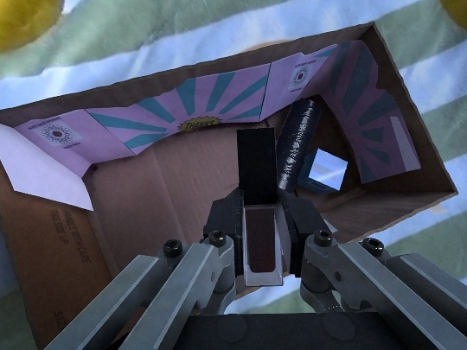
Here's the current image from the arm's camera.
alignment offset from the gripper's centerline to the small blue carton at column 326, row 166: Right: 3.2 in and down: 0.6 in.
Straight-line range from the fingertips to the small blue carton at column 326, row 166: 5.1 in.
